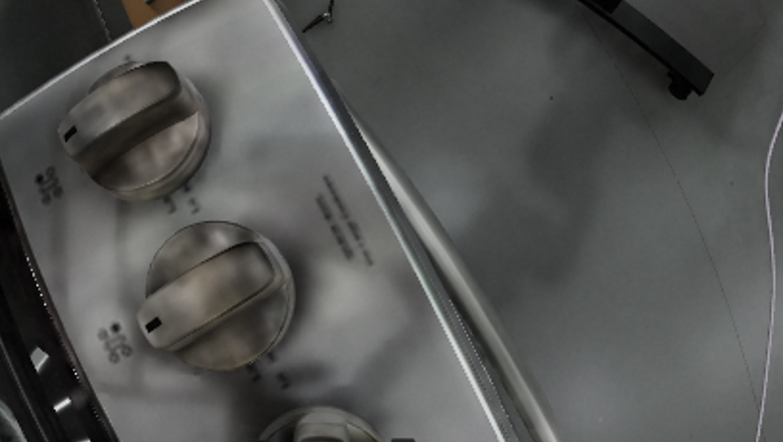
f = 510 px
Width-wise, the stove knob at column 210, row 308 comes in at 5.1 centimetres.
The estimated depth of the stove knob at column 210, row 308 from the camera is 14.1 centimetres.
